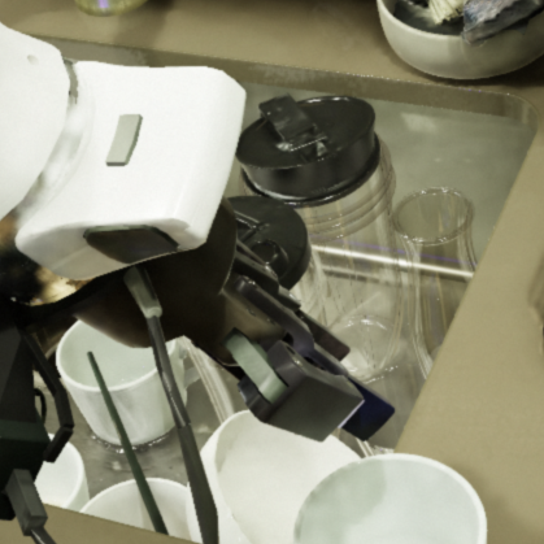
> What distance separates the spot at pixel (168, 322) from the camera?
59.6 centimeters
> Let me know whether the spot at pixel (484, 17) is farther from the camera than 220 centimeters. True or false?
false
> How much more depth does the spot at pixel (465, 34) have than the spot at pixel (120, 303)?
41.2 centimeters
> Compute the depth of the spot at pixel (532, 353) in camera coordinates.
86.1 centimeters
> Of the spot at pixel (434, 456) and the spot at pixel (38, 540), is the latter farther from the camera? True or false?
false
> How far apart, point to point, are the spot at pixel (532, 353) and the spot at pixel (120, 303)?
34.6 centimeters
